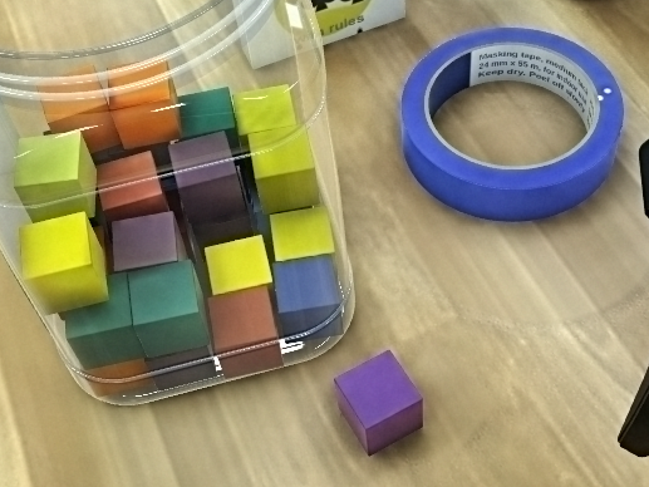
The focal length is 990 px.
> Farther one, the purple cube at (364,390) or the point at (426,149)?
point at (426,149)
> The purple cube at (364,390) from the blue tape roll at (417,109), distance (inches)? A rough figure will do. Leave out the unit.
6
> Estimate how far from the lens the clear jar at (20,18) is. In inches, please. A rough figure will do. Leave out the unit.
15
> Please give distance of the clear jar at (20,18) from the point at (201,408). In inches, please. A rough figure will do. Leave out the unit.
7
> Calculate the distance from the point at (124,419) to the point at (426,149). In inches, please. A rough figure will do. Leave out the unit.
7
